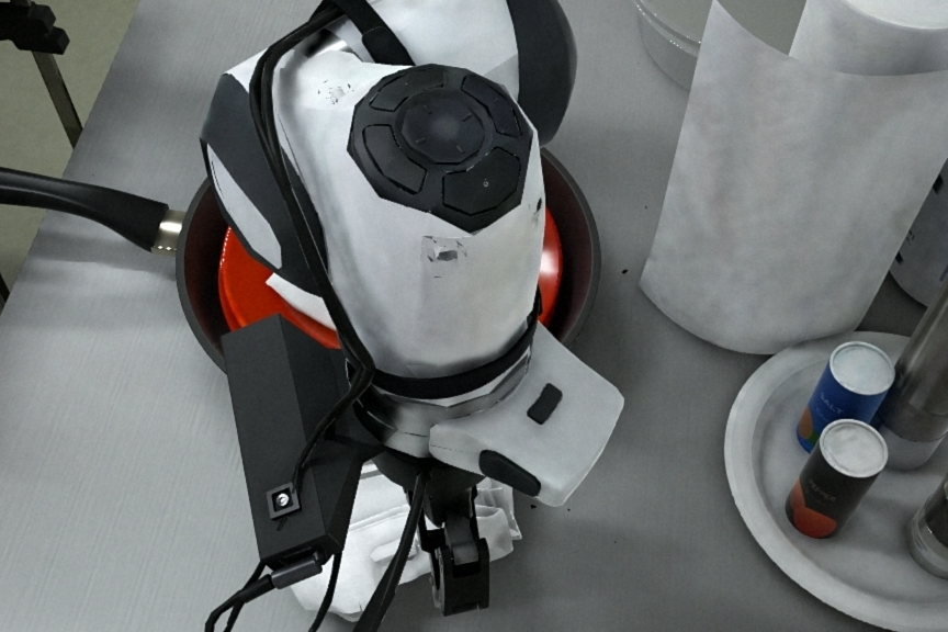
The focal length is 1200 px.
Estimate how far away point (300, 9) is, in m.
1.130
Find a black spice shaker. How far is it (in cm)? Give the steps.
Location: (832, 462)
Edge pixels: (807, 460), (863, 497)
Apparent size = sqrt((863 - 807)**2 + (497 - 460)**2) = 67 px
Actual size ~ 4.0 cm
Distance from the camera = focal length * actual size / apparent size = 1200 * 4.0 / 67 = 71.6 cm
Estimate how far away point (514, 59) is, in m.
0.539
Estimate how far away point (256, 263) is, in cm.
91.2
